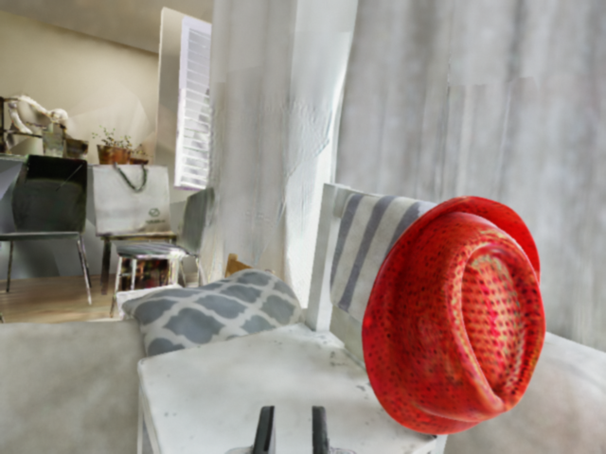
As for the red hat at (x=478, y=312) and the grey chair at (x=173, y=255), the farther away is the grey chair.
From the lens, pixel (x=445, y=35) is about 793 mm away.
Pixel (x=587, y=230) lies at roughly 601 mm from the camera.
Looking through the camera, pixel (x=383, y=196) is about 428 mm away.
